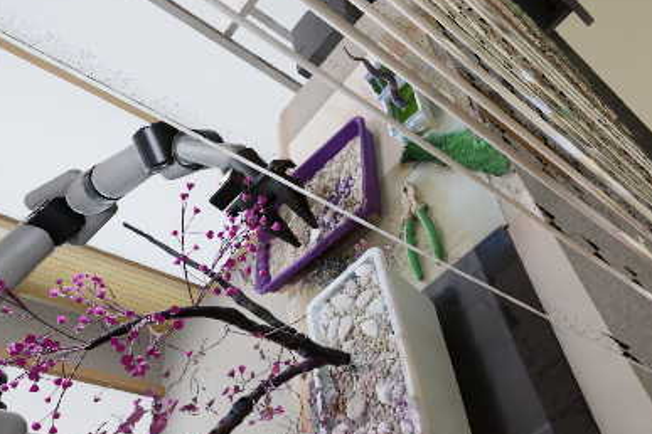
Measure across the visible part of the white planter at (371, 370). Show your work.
True size ≈ 16.5 cm
Opposite edges: (315, 382), (449, 355)
Size in the image = √((449 - 315)² + (382 - 355)²) = 137 px
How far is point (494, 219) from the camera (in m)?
0.775
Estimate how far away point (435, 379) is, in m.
0.647
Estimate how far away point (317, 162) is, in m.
1.160
